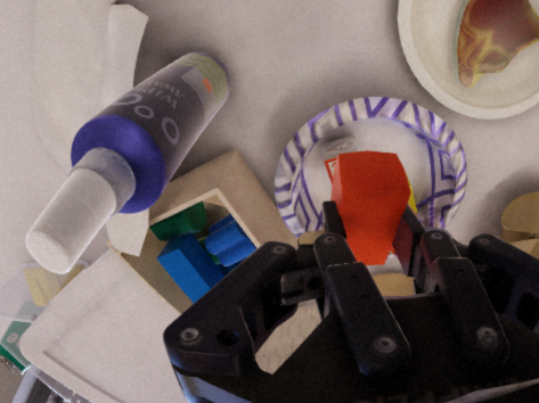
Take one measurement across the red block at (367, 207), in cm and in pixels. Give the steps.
Physical size ≈ 3.0 cm
Endpoints: (336, 204), (404, 211)
Size in pixels = √((404 - 336)² + (211 - 204)²) = 68 px
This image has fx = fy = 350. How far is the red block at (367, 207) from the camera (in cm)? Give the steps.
Distance from the camera = focal length · physical size / size in pixels = 350 · 3.0 / 68 = 15.4 cm
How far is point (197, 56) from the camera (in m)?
0.22
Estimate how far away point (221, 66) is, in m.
0.23
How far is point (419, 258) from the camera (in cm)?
13.0
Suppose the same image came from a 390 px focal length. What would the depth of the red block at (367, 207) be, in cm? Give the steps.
Distance from the camera = focal length · physical size / size in pixels = 390 · 3.0 / 68 = 17.2 cm
